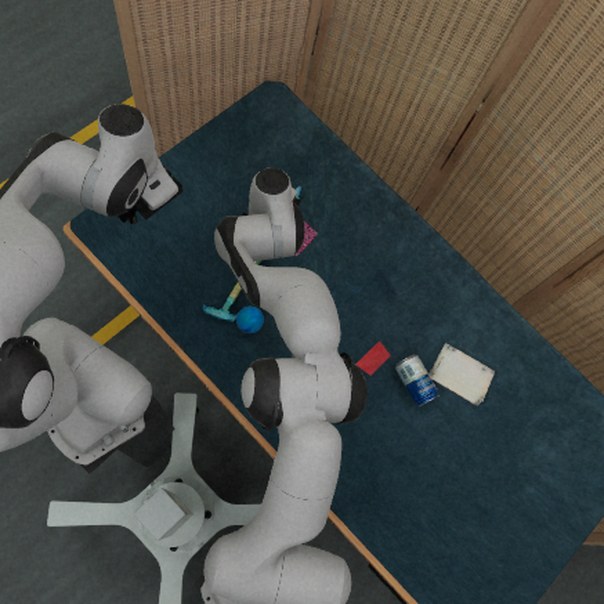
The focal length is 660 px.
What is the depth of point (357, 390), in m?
1.119
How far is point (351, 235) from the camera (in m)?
1.744
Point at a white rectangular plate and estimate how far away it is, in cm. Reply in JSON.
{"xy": [474, 376], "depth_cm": 167.3}
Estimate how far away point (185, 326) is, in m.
1.600
